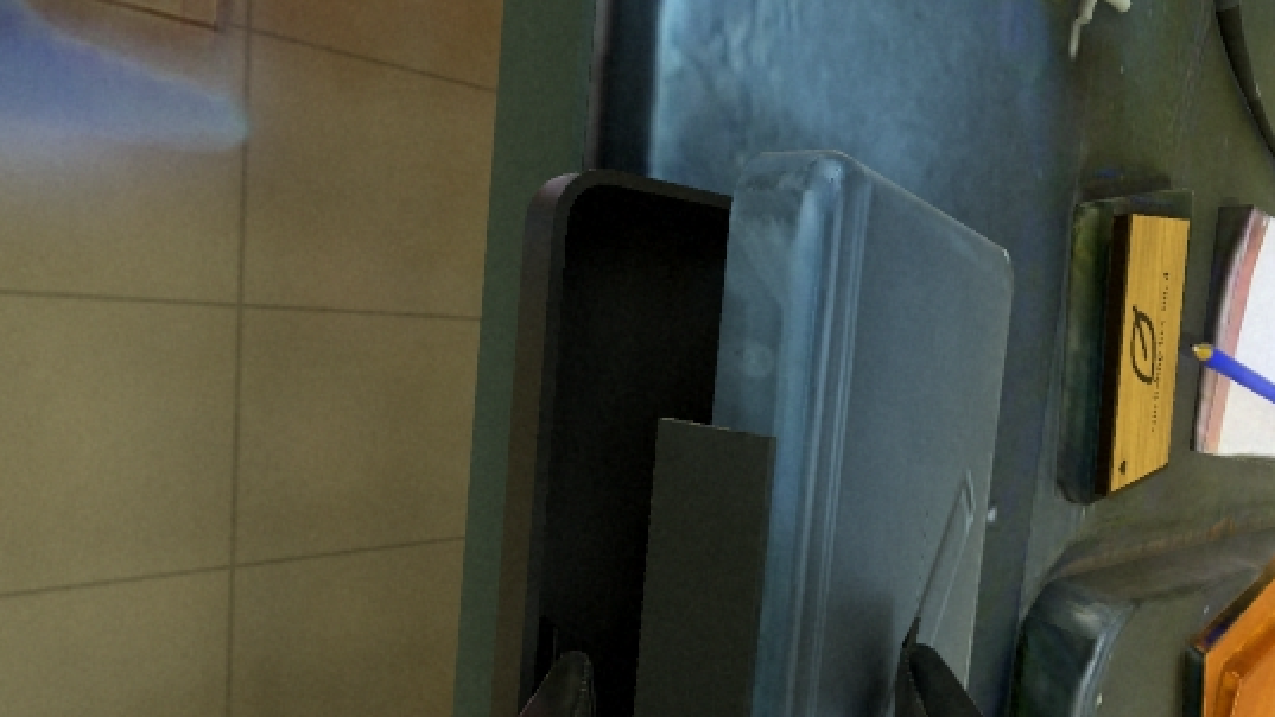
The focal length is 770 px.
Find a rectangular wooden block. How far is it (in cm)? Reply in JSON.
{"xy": [1140, 428], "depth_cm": 21.2}
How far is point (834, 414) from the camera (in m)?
0.080
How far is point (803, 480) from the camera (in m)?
0.077
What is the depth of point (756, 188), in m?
0.078
